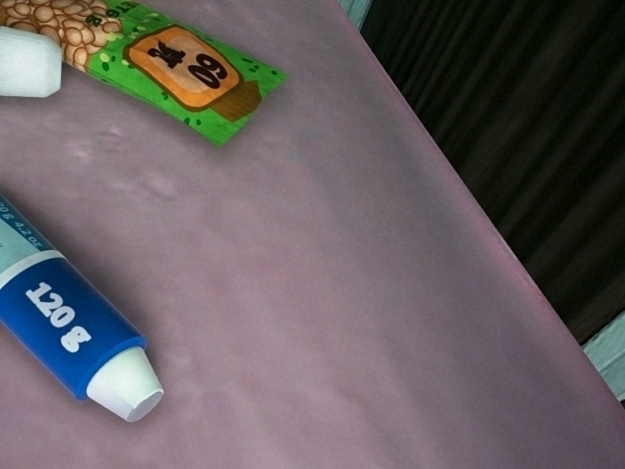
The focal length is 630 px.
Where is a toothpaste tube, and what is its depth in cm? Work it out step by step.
Position in the image: (45, 282)
Edge pixels: (11, 332), (76, 268)
Apparent size = √((76 − 11)² + (332 − 268)²) = 91 px
Actual size ≈ 3.8 cm
Depth = focal length × actual size ÷ apparent size = 630 × 3.8 ÷ 91 = 26.3 cm
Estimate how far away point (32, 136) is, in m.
0.364
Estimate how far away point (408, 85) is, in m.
0.815
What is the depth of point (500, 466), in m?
0.317
